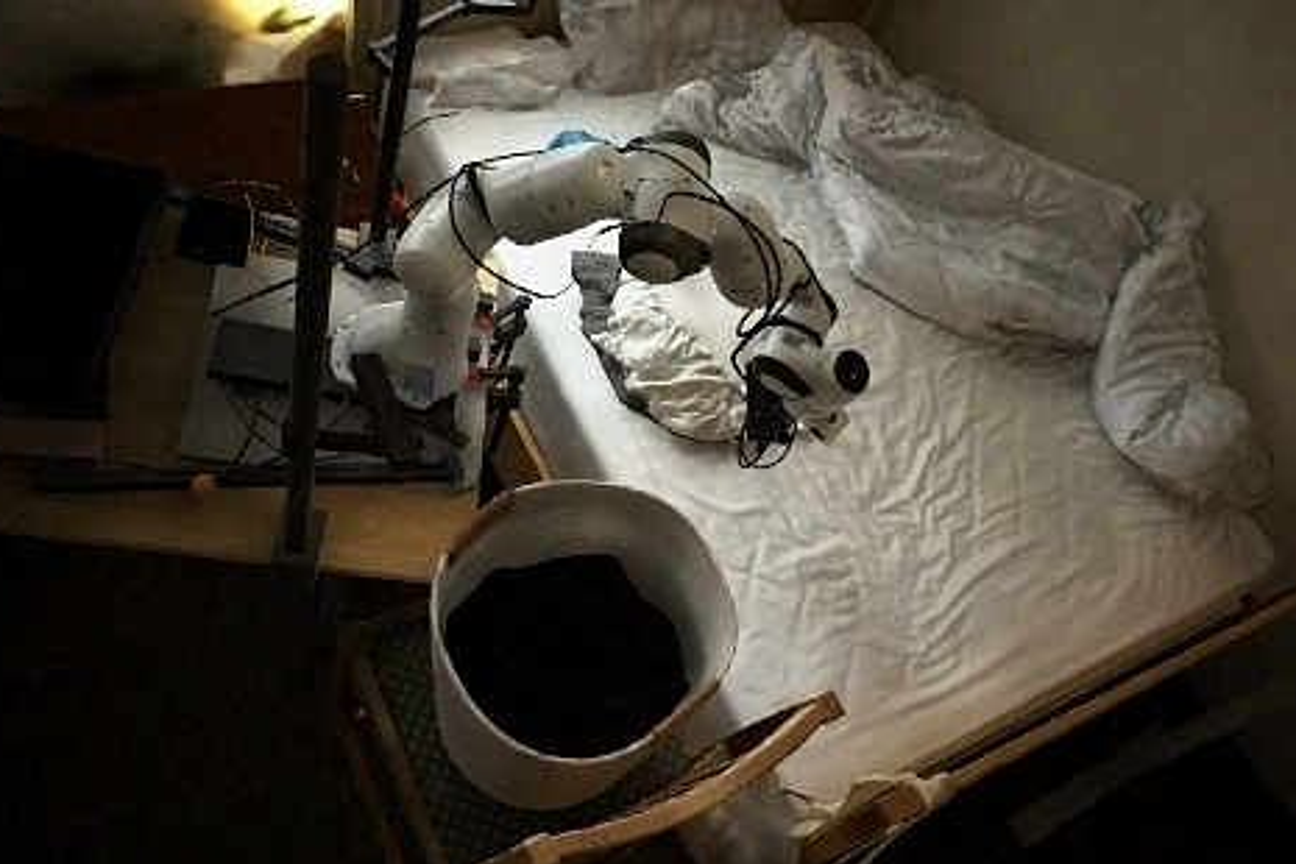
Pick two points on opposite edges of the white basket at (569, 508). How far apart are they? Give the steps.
True span ~ 46.7 cm
Edges: (443, 738), (691, 521)
Apparent span = sqrt((691 - 443)**2 + (738 - 521)**2) = 330 px
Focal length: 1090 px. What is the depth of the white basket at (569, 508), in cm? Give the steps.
Distance from the camera = focal length * true span / apparent span = 1090 * 46.7 / 330 = 154.3 cm
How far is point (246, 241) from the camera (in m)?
1.880
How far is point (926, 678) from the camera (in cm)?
198.8
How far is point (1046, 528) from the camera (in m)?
2.278
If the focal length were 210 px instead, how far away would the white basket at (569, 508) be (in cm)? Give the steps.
Distance from the camera = focal length * true span / apparent span = 210 * 46.7 / 330 = 29.7 cm
